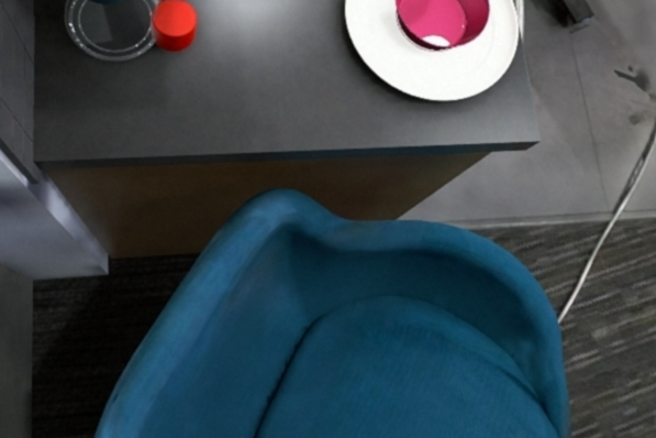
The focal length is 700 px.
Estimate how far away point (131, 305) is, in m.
1.558
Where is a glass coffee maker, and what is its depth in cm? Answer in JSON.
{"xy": [126, 3], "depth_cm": 74.3}
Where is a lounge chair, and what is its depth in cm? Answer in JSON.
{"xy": [346, 402], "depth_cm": 117.2}
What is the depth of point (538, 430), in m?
1.205
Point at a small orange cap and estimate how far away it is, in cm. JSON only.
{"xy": [166, 25], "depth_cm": 80.4}
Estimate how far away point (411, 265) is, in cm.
118.0
